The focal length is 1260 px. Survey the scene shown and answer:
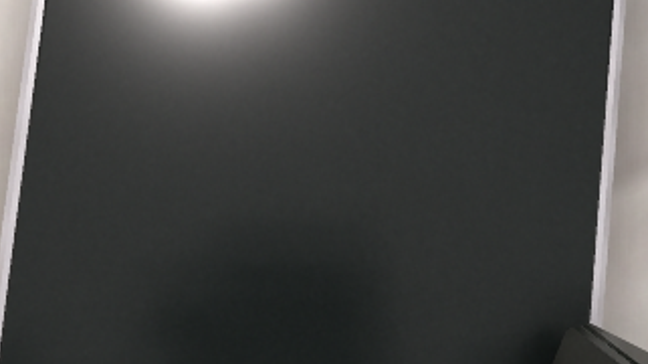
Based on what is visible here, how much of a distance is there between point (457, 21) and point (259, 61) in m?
0.025

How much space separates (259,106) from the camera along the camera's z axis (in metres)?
0.156

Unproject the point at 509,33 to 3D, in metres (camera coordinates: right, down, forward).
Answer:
(0.023, -0.019, 0.159)

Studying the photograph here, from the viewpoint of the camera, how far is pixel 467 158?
0.515 feet

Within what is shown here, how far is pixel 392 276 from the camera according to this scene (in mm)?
155

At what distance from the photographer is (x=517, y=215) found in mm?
156

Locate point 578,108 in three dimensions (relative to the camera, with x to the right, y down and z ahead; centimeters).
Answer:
(3.2, -0.9, 15.9)

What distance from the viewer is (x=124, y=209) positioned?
0.154 m

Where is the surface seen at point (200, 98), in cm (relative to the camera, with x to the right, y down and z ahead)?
(-1.5, -1.0, 15.6)

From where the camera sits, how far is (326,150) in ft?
0.512

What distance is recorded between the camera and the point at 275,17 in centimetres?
15.8

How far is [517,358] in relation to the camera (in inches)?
6.07

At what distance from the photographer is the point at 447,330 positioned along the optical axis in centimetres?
15.4

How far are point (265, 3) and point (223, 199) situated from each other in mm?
25
